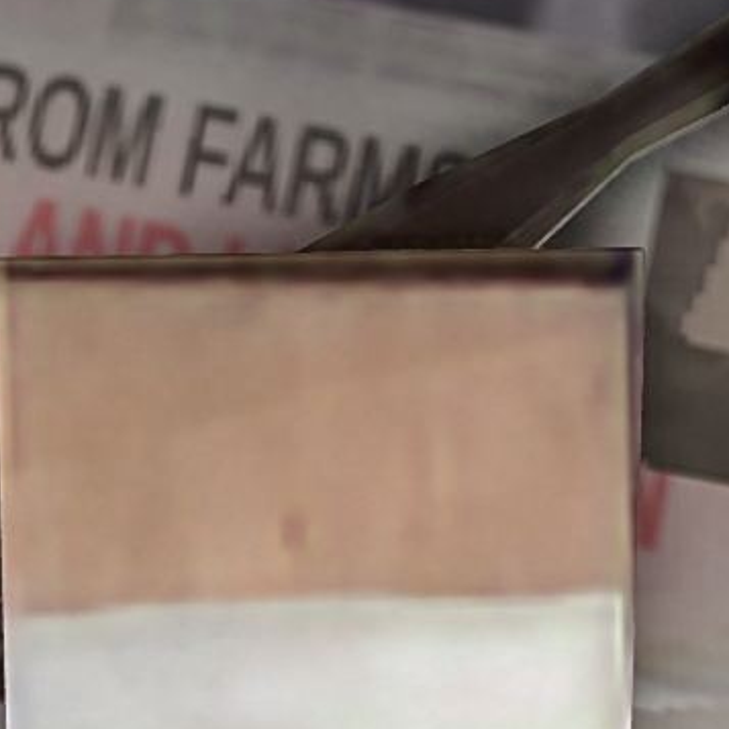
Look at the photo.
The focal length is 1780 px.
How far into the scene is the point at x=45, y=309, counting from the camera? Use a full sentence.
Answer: The point at x=45, y=309 is at a depth of 20.1 cm.
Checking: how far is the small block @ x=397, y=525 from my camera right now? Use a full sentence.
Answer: Seen from the camera, the small block @ x=397, y=525 lies at a depth of 20.0 cm.
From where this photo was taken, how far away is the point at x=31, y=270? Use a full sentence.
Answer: Along the camera's viewing axis, the point at x=31, y=270 is 20.2 cm out.
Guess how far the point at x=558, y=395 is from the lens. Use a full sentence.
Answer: From where the picture was taken, the point at x=558, y=395 is about 20.0 cm away.
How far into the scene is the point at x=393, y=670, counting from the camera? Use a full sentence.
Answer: From the viewpoint of this photo, the point at x=393, y=670 is 19.9 cm away.
